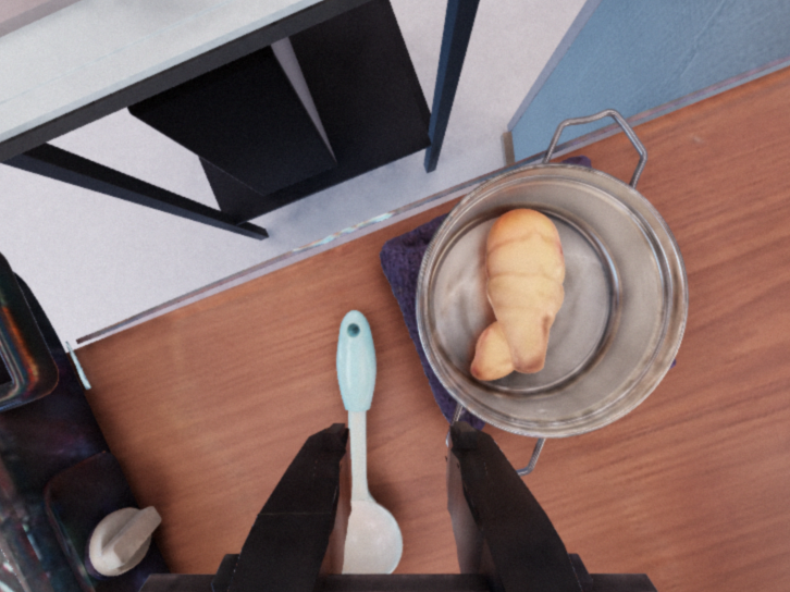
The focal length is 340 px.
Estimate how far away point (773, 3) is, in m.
0.258
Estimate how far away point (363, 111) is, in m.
0.679
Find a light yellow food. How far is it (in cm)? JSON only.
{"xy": [514, 255], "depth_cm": 13.3}
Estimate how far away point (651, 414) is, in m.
0.170
